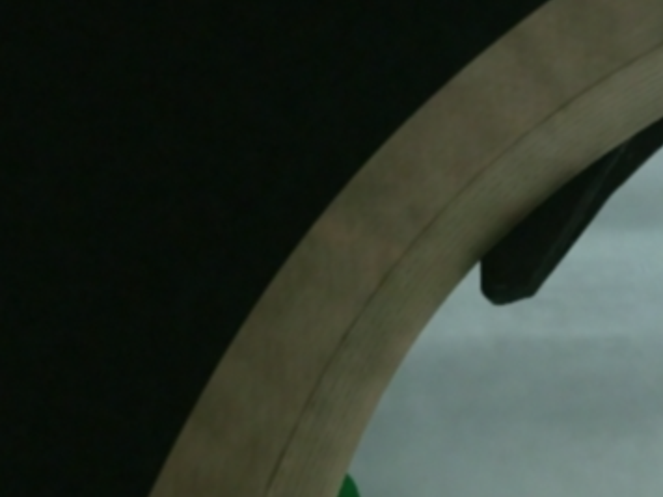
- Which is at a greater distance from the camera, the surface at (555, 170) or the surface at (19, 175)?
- The surface at (555, 170)
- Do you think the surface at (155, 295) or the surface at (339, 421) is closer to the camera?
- The surface at (155, 295)
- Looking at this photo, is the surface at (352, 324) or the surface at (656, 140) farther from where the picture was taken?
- The surface at (656, 140)
